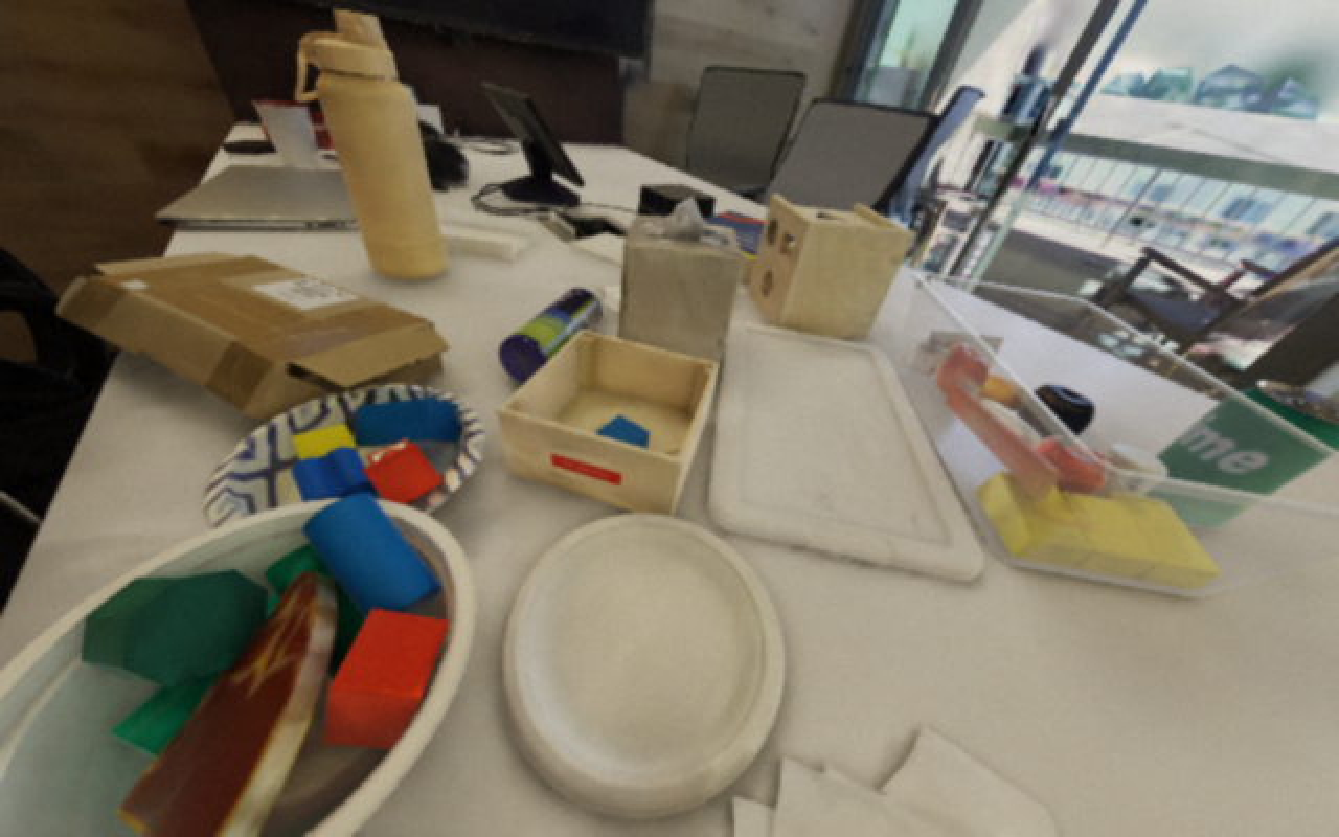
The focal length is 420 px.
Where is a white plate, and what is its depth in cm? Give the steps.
Position in the image: (626, 674)
Opposite edges: (497, 665), (784, 665)
Size in pixels = 784 − 497 = 287 px
Physical size ≈ 14.6 cm
Distance = focal length × physical size ÷ size in pixels = 420 × 14.6 ÷ 287 = 21.4 cm
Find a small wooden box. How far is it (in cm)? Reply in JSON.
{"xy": [586, 396], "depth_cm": 40.0}
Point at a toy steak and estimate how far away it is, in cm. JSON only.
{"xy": [206, 768], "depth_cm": 14.0}
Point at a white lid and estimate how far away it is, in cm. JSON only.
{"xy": [856, 455], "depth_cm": 37.9}
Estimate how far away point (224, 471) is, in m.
0.244
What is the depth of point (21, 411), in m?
0.822
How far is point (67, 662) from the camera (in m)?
0.157
